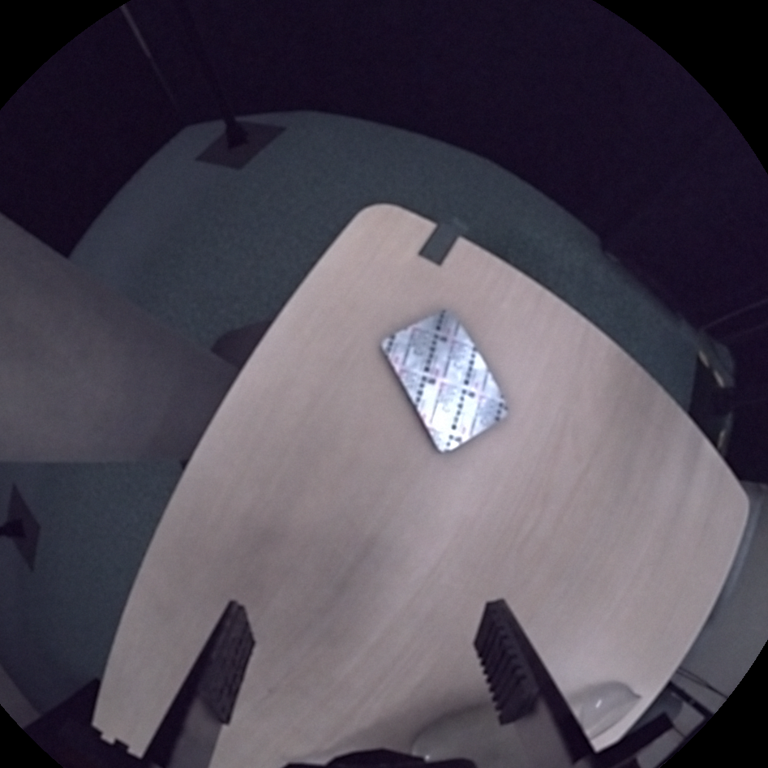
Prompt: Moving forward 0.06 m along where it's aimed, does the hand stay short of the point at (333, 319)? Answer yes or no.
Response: yes

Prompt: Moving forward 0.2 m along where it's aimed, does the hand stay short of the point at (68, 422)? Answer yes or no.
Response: no

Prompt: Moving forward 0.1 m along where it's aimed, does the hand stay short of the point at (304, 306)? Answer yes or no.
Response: yes

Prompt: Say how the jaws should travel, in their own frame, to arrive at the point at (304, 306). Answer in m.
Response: 0.044 m left / 0.122 m up / 0.162 m forward

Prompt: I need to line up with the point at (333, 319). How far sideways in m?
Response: 0.022 m left

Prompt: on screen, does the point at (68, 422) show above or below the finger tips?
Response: above

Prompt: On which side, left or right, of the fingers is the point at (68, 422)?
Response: left

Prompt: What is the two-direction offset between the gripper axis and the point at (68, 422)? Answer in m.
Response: 0.218 m left / 0.049 m up

